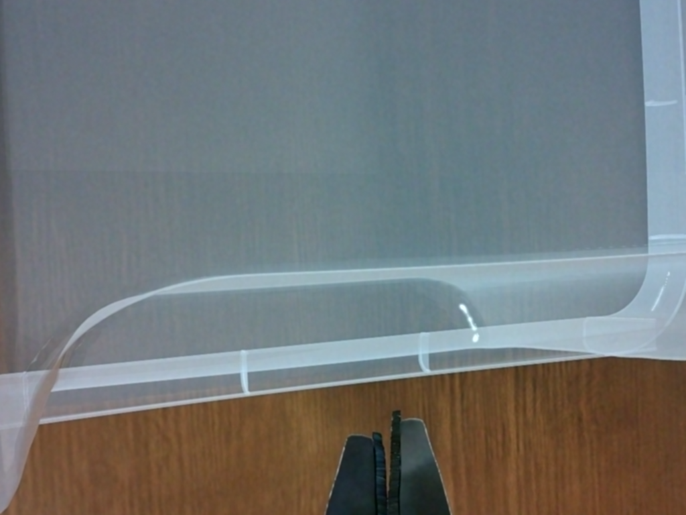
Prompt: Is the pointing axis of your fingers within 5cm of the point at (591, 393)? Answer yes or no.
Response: no

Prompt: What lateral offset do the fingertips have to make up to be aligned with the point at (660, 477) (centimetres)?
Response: right 9.5cm

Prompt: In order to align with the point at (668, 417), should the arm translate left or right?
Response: right

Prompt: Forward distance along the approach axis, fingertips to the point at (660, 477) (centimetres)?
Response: 8.1cm

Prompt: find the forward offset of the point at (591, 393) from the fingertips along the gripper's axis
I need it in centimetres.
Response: 9.1cm

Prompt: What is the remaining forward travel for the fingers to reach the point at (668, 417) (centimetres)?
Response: 9.4cm

